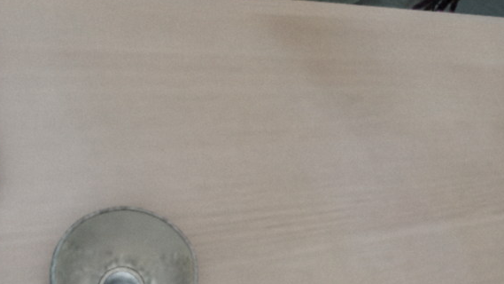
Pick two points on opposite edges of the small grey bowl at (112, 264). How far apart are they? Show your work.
Actual size ≈ 7.2 cm
Edge pixels: (49, 275), (198, 275)
Size in the image = 198 - 49 = 149 px
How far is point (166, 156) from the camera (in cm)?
33.8
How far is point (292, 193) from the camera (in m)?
0.36
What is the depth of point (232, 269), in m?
0.31
